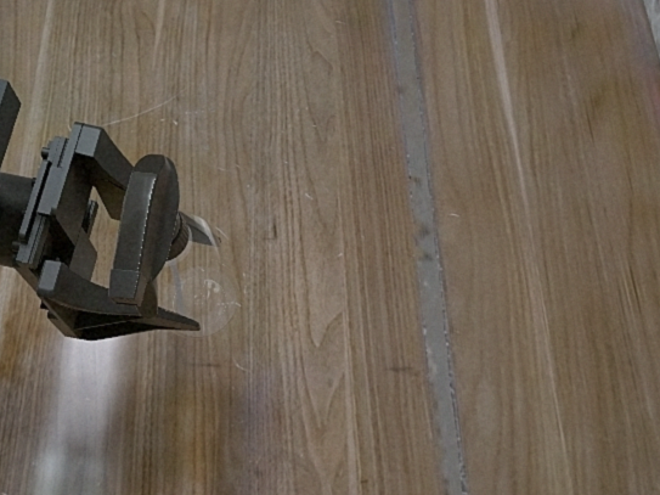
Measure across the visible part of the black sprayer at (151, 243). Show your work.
Physical size ≈ 8.9 cm
Edges: (139, 313), (167, 157)
Size in pixels = √((167 − 139)² + (313 − 157)²) = 158 px
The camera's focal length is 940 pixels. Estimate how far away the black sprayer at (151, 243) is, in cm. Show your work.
Distance from the camera = focal length × physical size / size in pixels = 940 × 8.9 / 158 = 52.9 cm
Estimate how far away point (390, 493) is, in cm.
71.8
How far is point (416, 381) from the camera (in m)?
0.767
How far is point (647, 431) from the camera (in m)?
0.771
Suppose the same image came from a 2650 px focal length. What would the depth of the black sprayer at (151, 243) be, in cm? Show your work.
Distance from the camera = focal length × physical size / size in pixels = 2650 × 8.9 / 158 = 149.3 cm
